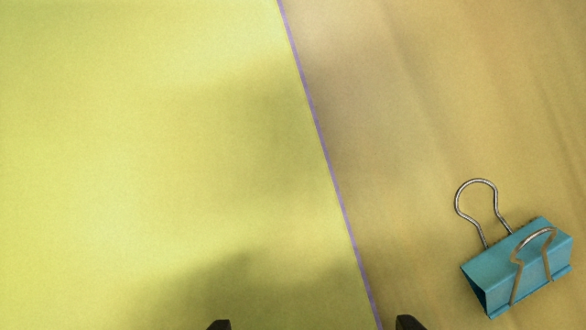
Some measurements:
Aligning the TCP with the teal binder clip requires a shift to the right.
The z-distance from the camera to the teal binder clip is 18 centimetres.
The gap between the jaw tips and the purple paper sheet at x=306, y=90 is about 9 centimetres.
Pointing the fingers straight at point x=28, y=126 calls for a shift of 8 centimetres to the left and 2 centimetres up.
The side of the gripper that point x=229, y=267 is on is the left.
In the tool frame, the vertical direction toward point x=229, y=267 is down.
